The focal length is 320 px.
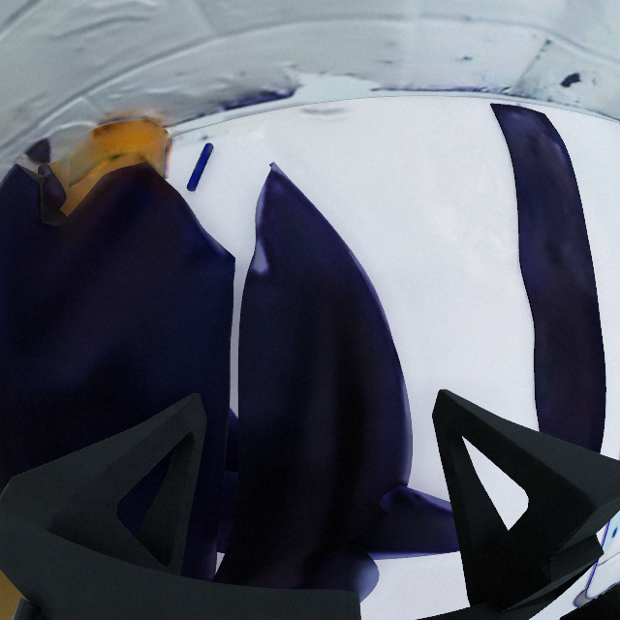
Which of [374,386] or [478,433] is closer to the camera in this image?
[478,433]

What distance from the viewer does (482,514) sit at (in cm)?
7.6

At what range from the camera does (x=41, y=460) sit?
0.10m

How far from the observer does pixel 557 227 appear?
0.14 meters

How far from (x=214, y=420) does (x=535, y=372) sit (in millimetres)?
162

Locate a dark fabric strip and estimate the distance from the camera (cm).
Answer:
(569, 299), 13.7 cm

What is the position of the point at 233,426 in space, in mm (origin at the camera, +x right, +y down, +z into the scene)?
(-37, 56, 142)

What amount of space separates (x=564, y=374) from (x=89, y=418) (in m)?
0.24

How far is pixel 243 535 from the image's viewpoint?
0.11m

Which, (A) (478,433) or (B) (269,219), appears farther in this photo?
(B) (269,219)

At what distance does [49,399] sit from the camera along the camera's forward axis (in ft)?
0.36

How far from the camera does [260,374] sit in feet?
0.39

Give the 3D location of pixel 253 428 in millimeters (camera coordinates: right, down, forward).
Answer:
(-22, 47, 117)

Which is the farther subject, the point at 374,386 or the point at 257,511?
the point at 374,386

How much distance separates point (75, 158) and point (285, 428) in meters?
0.23

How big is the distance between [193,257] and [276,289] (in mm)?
38

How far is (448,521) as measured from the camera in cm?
12.2

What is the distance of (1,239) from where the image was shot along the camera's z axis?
0.12 meters
